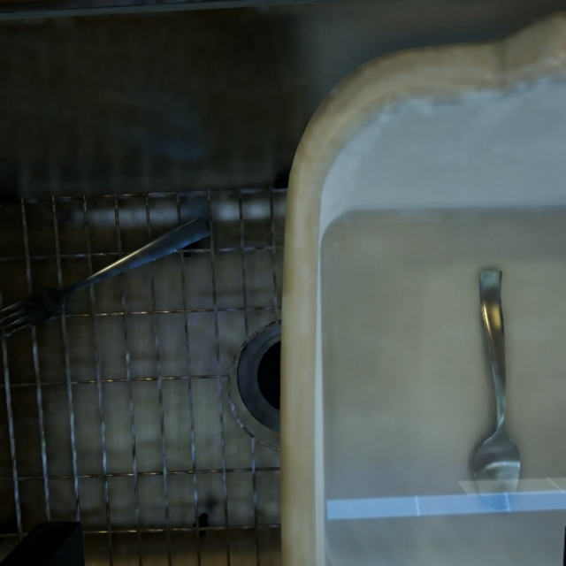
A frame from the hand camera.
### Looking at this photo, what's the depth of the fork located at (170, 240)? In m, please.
Approx. 0.316 m.

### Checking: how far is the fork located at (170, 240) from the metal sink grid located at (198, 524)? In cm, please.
Approx. 25.5 cm.

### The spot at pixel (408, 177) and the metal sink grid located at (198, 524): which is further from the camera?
The metal sink grid located at (198, 524).

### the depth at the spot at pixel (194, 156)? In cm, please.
Approx. 25.6 cm.

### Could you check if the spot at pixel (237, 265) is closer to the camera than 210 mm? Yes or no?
No.

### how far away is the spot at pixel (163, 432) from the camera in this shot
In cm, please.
Approx. 32.9 cm.

